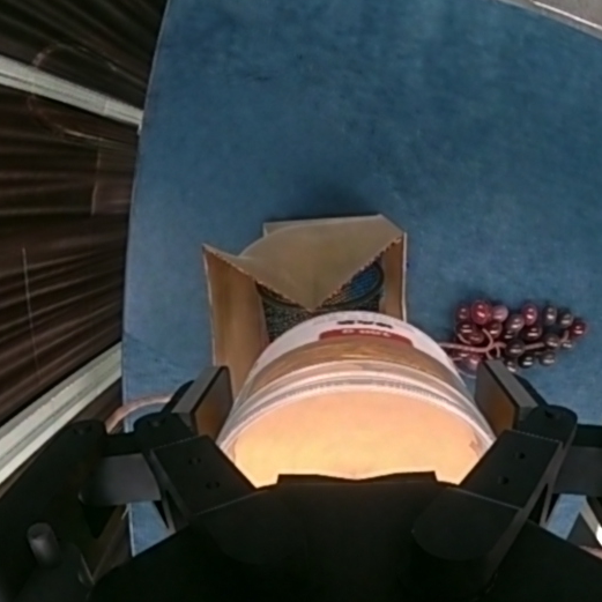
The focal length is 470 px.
Looking through the camera, the dark red grapes at x=483, y=312 are about 41.7 cm away.
The z-distance from the camera to the surface at x=158, y=365 is 50.2 cm.
The camera depth at the surface at x=185, y=281 is 47.7 cm.
From the viewpoint of this photo, the surface at x=295, y=60 is 41.9 cm away.
The surface at x=198, y=96 sits 43.4 cm from the camera.
Out of the surface at x=425, y=290 and the surface at x=142, y=485, closest to the camera is the surface at x=142, y=485.
Measured from the camera, the surface at x=410, y=126 is 42.3 cm away.
